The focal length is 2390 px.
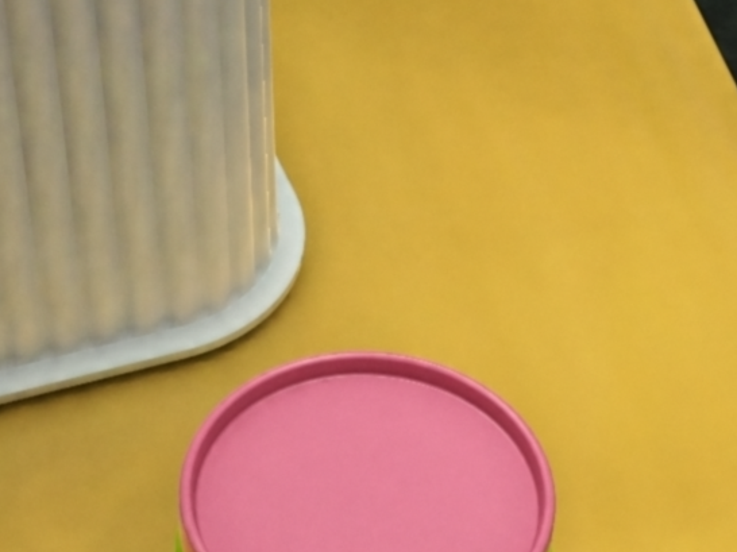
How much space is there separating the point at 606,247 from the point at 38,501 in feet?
0.36

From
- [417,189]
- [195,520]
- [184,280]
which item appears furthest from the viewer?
[417,189]

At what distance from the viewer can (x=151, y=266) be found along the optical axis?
1.233ft

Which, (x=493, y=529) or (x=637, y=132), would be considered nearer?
(x=493, y=529)

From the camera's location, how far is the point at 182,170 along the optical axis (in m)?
0.36

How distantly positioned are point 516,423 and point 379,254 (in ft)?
0.36

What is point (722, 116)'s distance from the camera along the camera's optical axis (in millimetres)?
436

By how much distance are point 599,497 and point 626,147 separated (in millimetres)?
82

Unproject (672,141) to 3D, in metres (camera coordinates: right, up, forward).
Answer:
(0.055, 0.024, 0.431)

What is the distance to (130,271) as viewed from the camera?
37.5 cm

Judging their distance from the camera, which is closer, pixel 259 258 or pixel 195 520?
pixel 195 520

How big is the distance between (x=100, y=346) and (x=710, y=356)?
0.328ft

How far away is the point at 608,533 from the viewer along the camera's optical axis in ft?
1.20

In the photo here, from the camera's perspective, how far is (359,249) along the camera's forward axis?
1.339ft

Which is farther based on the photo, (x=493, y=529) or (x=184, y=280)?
(x=184, y=280)

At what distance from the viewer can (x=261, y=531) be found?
0.29 metres

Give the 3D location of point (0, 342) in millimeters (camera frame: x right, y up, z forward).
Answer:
(-57, -10, 375)

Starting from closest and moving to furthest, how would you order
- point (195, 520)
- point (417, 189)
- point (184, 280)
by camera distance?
1. point (195, 520)
2. point (184, 280)
3. point (417, 189)

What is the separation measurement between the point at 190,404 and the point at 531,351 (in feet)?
0.19

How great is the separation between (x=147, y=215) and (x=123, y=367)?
2.8cm

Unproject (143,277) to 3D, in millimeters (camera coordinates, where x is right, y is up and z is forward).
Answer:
(-35, 0, 376)

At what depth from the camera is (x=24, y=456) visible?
1.223 feet

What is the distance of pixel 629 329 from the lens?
15.65 inches
